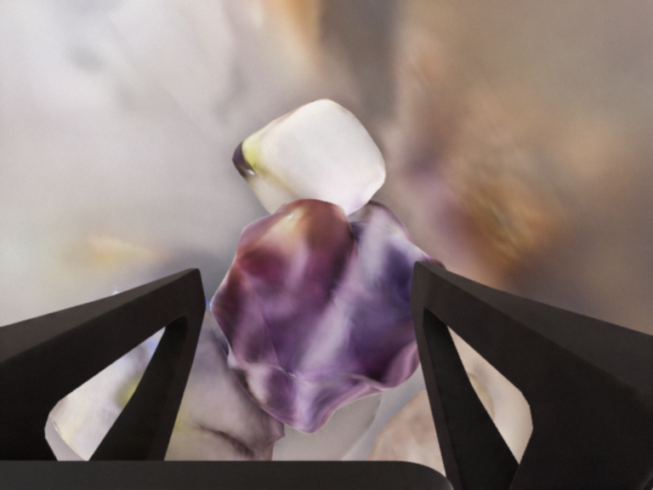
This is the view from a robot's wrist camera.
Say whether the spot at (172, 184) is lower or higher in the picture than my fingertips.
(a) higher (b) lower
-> a
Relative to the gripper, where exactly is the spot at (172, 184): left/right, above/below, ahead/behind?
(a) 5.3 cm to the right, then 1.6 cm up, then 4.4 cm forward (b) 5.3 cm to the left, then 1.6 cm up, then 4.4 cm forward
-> b
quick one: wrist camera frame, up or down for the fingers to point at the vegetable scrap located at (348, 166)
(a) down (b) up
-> b
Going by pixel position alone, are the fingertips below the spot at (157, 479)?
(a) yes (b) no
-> b
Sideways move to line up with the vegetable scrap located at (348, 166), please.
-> 1.3 cm to the right
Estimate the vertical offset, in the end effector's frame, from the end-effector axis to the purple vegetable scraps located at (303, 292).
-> 0.8 cm down
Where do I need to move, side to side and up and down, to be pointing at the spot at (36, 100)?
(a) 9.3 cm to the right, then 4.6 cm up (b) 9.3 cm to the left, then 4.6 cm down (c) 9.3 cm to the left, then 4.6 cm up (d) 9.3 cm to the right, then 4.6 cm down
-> c
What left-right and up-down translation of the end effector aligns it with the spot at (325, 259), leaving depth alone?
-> 0.6 cm to the right, then 0.1 cm up
